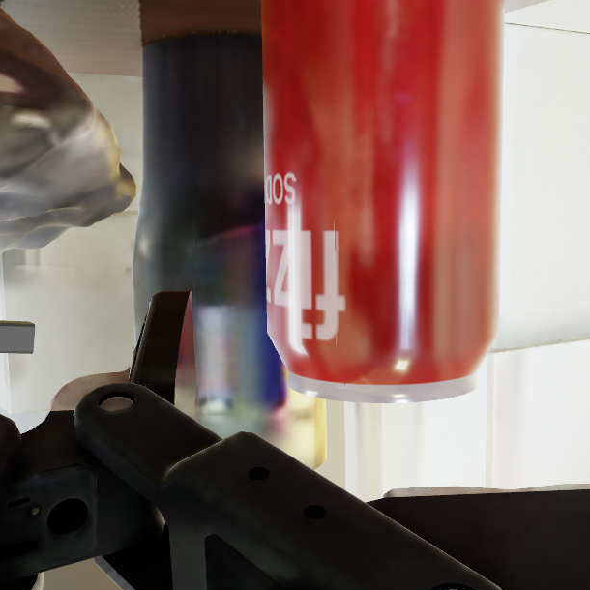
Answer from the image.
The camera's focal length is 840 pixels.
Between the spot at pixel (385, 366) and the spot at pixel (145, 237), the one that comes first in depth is the spot at pixel (385, 366).
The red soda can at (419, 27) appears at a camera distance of 205 millimetres.
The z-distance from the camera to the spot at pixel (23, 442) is 115 millimetres.
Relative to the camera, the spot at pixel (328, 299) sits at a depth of 216 millimetres.
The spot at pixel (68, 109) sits 194 millimetres from the camera.
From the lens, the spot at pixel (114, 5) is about 284 millimetres away.
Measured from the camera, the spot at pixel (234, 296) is 337 millimetres away.
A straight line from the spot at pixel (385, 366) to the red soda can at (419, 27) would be 84 millimetres long.
